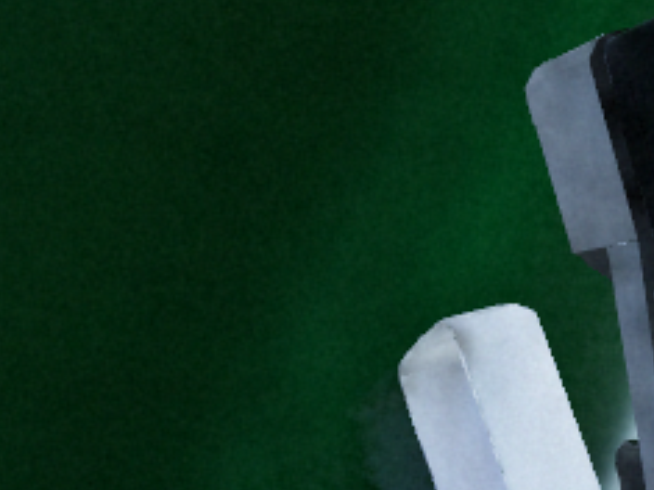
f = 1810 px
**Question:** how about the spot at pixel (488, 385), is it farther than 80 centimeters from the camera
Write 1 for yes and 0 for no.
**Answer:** 0

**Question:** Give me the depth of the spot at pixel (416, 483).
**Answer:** 34.2 centimeters.

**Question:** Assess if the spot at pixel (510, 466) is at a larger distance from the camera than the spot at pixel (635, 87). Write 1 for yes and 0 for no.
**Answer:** 1

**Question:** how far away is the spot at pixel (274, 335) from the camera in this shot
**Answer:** 34.5 centimeters.

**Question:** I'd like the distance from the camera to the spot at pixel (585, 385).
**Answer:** 35.5 centimeters.

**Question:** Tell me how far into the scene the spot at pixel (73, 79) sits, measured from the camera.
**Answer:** 35.2 centimeters.

